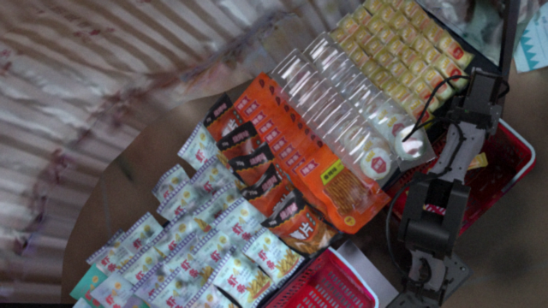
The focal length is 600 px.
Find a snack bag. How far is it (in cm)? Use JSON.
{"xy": [121, 293], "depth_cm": 149.3}
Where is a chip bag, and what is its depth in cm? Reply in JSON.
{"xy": [318, 235], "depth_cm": 138.0}
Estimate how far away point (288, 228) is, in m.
1.360
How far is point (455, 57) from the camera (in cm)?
141.1
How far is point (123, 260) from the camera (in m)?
1.538
